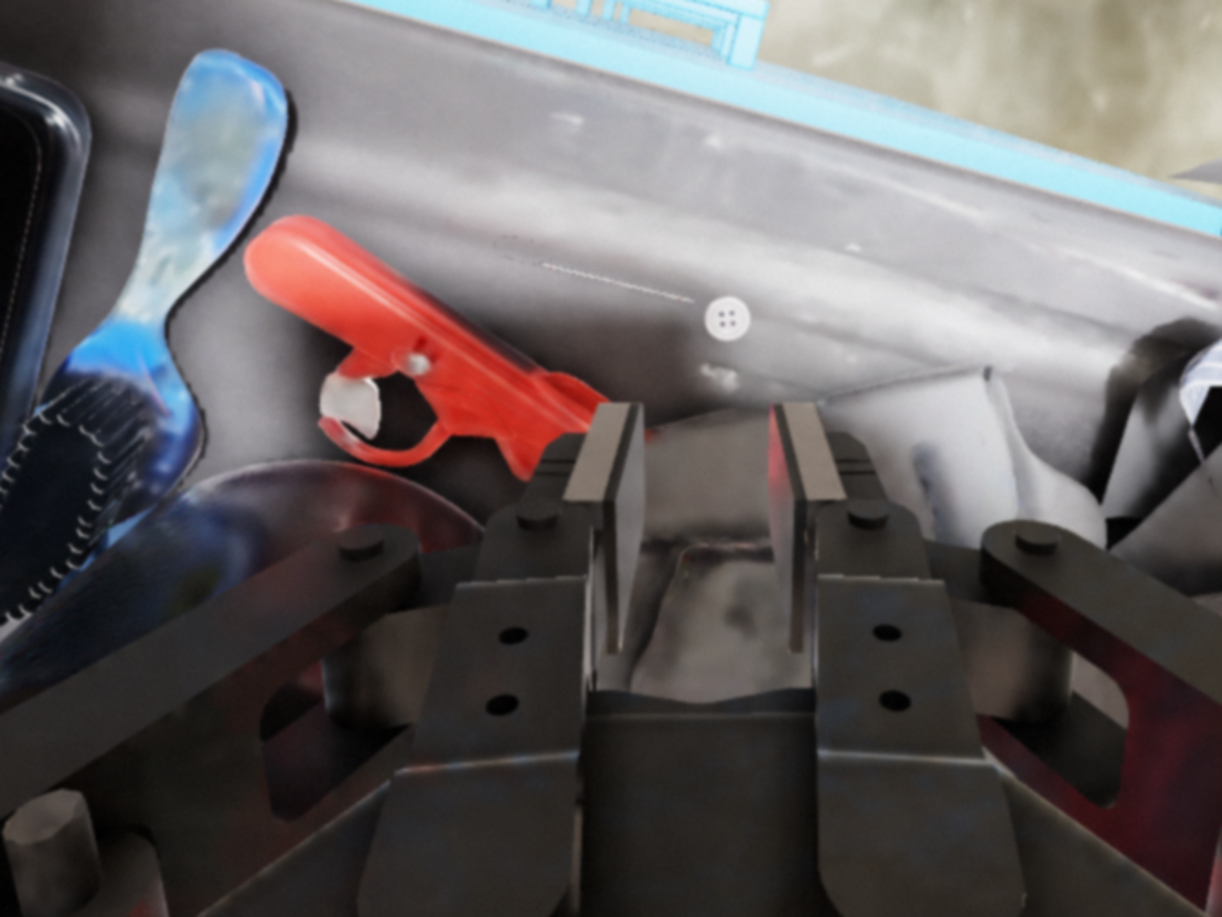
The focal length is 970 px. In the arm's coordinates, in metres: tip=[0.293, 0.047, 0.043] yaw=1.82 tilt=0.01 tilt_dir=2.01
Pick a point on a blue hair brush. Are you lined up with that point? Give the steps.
Blue hair brush: pixel (61, 518)
Going straight down, the gripper lands at: (704, 311)
Error right in the picture ≈ -0.149 m
Error up in the picture ≈ -0.044 m
Picture right, in the arm's axes = (cos(yaw), sin(yaw)) = (cos(1.82), sin(1.82)) = (-0.247, 0.969)
Picture up, in the arm's axes = (-sin(yaw), cos(yaw)) = (-0.969, -0.247)
Move = error right × picture right + error up × picture up = -0.149 × (-0.247, 0.969) + (-0.044) × (-0.969, -0.247) = (0.079, -0.134) m
Goal = tip + move = (0.293, 0.047) + (0.079, -0.134) = (0.372, -0.087) m
Length of the move = √(0.079² + (-0.134)²) = 0.156 m
Lined up (within 0.02 m)? 0.156 ≥ 0.02, so no
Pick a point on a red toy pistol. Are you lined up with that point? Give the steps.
Red toy pistol: pixel (386, 306)
Going straight down, the gripper lands at: (704, 311)
Error right in the picture ≈ -0.073 m
Error up in the picture ≈ 0.005 m
Picture right, in the arm's axes = (cos(yaw), sin(yaw)) = (cos(1.82), sin(1.82)) = (-0.247, 0.969)
Picture up, in the arm's axes = (-sin(yaw), cos(yaw)) = (-0.969, -0.247)
Move = error right × picture right + error up × picture up = -0.073 × (-0.247, 0.969) + 0.005 × (-0.969, -0.247) = (0.013, -0.072) m
Goal = tip + move = (0.293, 0.047) + (0.013, -0.072) = (0.306, -0.025) m
Length of the move = √(0.013² + (-0.072)²) = 0.073 m
Lined up (within 0.02 m)? 0.073 ≥ 0.02, so no
